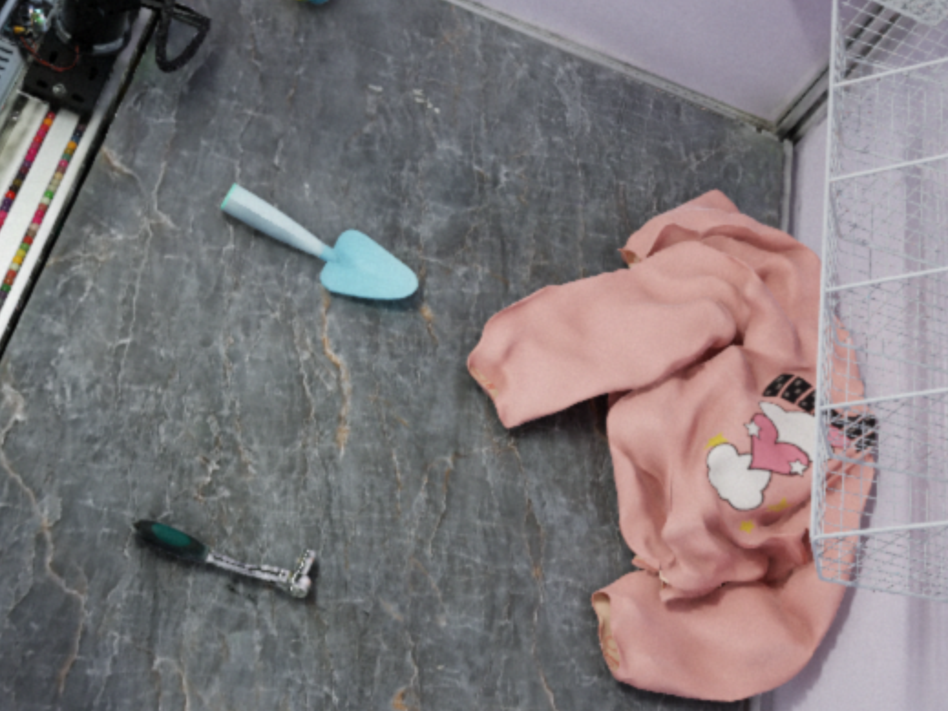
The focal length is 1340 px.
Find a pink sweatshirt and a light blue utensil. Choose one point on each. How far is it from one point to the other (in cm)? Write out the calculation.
Pink sweatshirt: at (702, 351), depth ≈ 125.0 cm
Light blue utensil: at (364, 260), depth ≈ 127.7 cm
Gap across the image ≈ 32.7 cm
Depth gap = 127.7 − 125.0 = 2.7 cm
Total distance = √(gap across the image² + depth gap²) = √(32.7² + 2.7²) = 32.8 cm
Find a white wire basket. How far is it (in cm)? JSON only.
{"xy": [833, 59], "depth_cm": 115.4}
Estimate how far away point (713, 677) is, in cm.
116.5
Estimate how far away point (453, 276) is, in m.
1.31
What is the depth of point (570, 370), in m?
1.24
